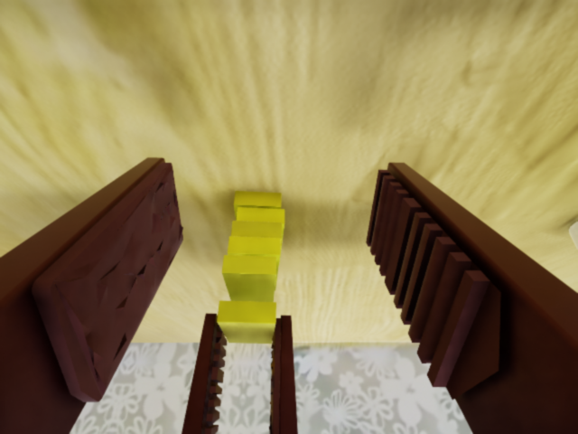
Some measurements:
Q: As seen in the photo, which lies farther from the camera: point x=3, y=3 or the yellow domino at x=254, y=286?
A: The yellow domino at x=254, y=286
Q: How far off is point x=186, y=32 from whoever took this picture?
A: 7.7 cm
Q: does point x=433, y=12 exceed 4.5 cm in distance from the camera
A: Yep
